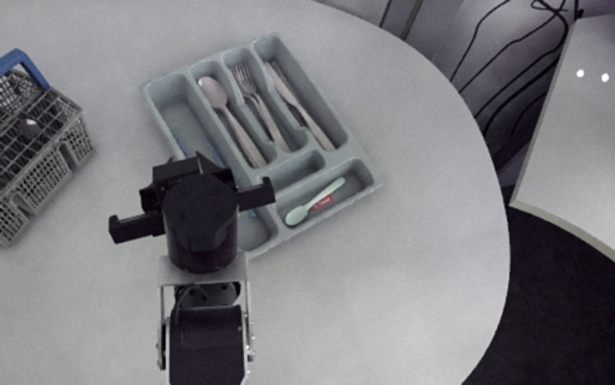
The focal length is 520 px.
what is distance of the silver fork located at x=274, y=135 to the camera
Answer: Around 0.926 metres.
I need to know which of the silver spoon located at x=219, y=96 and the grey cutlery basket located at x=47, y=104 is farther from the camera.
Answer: The silver spoon, by depth.
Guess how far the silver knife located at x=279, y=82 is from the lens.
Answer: Maybe 0.982 metres.
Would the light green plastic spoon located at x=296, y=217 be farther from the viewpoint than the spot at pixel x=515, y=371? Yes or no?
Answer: no
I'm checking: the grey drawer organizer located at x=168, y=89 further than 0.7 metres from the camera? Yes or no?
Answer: yes
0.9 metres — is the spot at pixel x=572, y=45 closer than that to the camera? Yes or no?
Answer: no
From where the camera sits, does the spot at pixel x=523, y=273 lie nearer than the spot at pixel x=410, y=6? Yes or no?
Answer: no
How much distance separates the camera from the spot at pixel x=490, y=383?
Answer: Depth: 1.554 metres.
